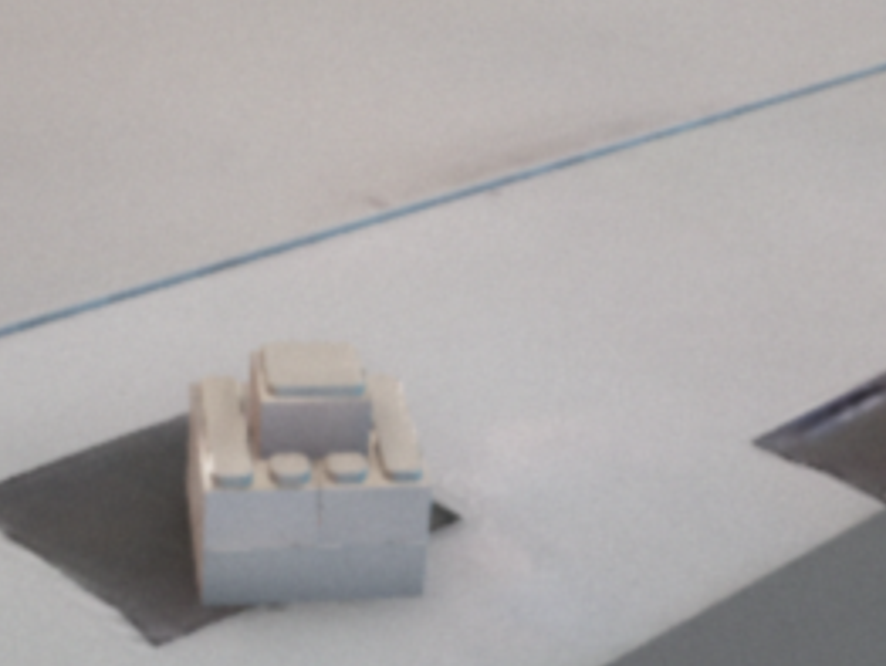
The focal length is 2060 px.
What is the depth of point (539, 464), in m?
0.342
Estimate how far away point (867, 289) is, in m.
0.424
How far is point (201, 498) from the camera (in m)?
0.291
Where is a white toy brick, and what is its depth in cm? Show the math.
Pixel: (292, 458)
Endpoints: (302, 341), (314, 601)
Span in the image = sqrt((314 - 302)**2 + (601 - 341)**2) = 260 px
Physical span ~ 3.8 cm
Distance = focal length * physical span / span in the image = 2060 * 3.8 / 260 = 30.1 cm
